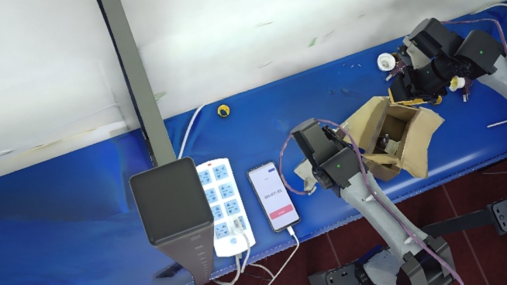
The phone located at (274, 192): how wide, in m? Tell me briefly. The estimated width of the phone located at (274, 192) is 0.07 m.
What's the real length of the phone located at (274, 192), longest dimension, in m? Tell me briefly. The span of the phone located at (274, 192) along its longest direction is 0.16 m.
